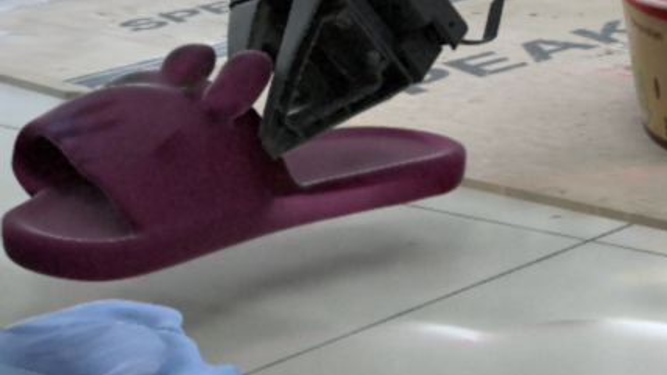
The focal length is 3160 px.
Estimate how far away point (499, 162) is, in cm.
154.9
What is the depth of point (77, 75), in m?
1.751
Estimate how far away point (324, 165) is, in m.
1.414
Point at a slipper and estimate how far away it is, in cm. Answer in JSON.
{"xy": [133, 199], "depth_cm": 130.0}
